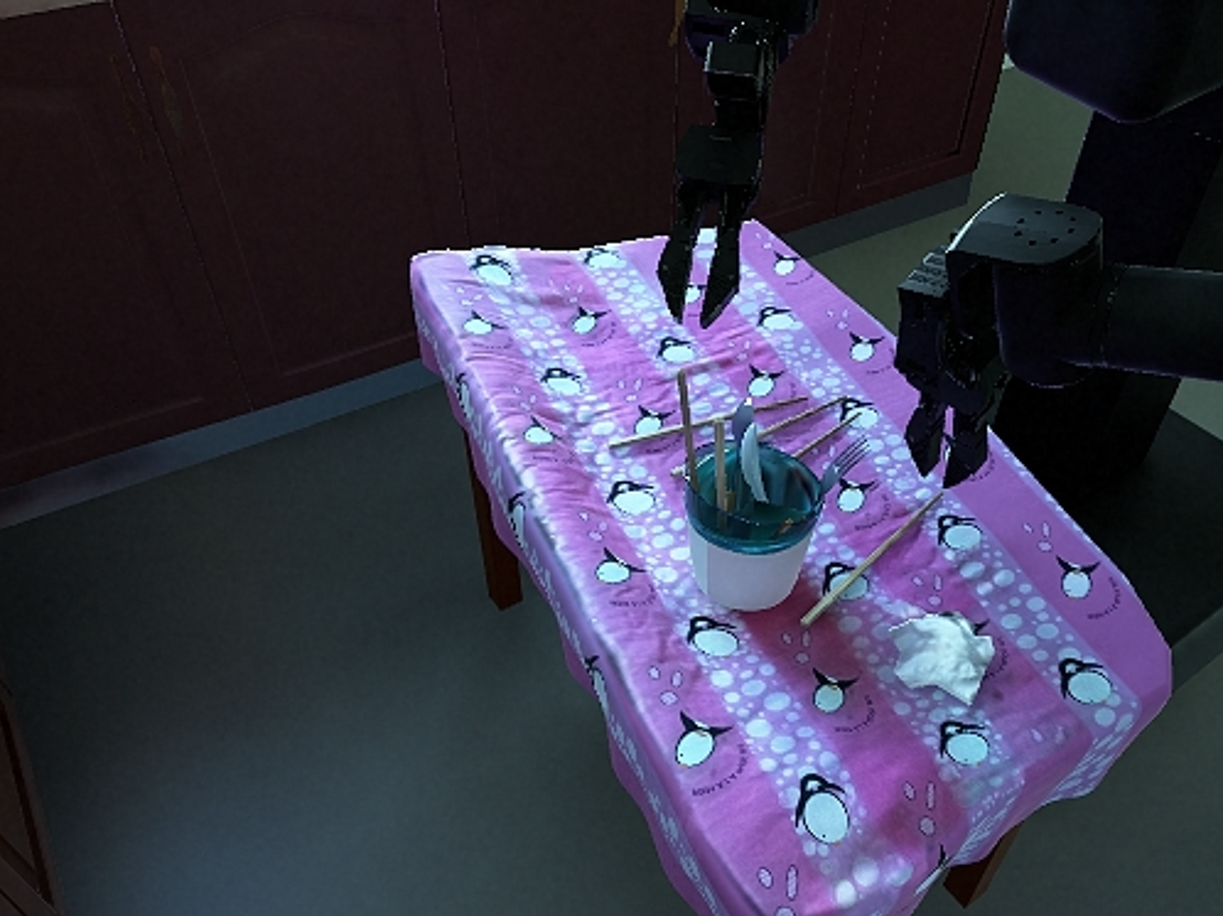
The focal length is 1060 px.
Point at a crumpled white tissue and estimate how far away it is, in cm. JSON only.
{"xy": [931, 637], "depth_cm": 95.8}
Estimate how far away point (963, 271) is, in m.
0.789
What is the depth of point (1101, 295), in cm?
75.8
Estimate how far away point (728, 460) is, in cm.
98.1
